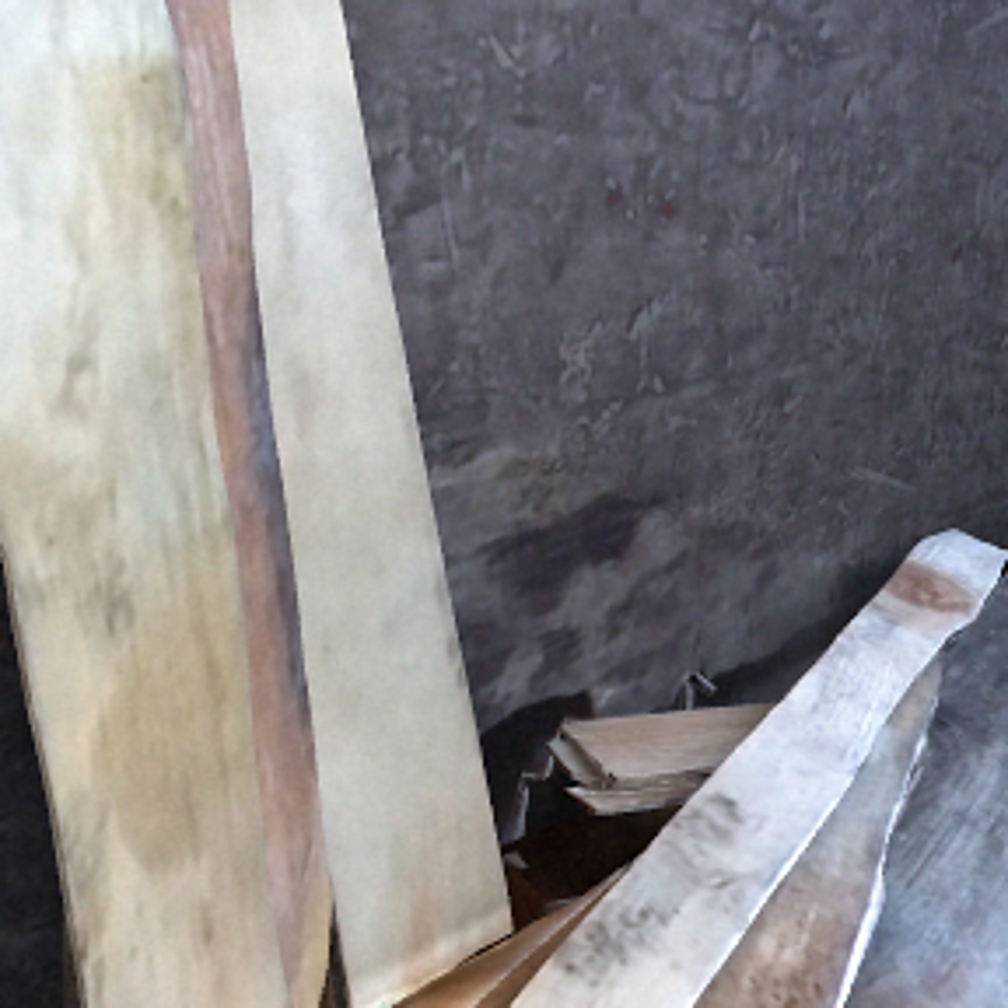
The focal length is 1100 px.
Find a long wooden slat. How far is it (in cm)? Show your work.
Pixel: (792, 789)
Opposite edges: (732, 754), (818, 831)
Span in pixels = √((818 − 732)² + (831 − 754)²) = 115 px
Real span ≈ 3.5 cm
Distance from the camera = focal length × real span ÷ span in pixels = 1100 × 3.5 ÷ 115 = 33.5 cm
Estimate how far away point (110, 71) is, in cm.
18.0
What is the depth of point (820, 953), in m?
0.29
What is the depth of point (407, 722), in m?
0.28
